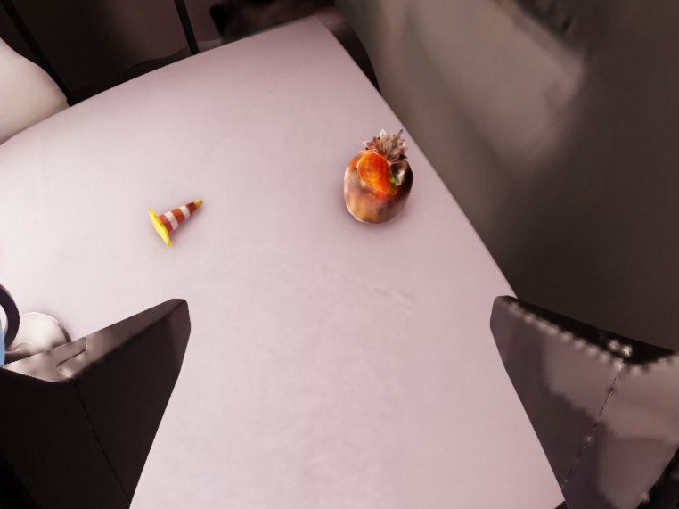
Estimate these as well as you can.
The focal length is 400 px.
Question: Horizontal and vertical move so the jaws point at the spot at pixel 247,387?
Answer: left: 2.5 inches / down: 5.8 inches

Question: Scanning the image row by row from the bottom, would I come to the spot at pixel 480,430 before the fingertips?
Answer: yes

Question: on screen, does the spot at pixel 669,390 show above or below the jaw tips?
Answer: below

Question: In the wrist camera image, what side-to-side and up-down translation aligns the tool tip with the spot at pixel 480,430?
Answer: right: 4.6 inches / down: 7.1 inches

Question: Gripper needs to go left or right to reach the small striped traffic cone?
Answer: left

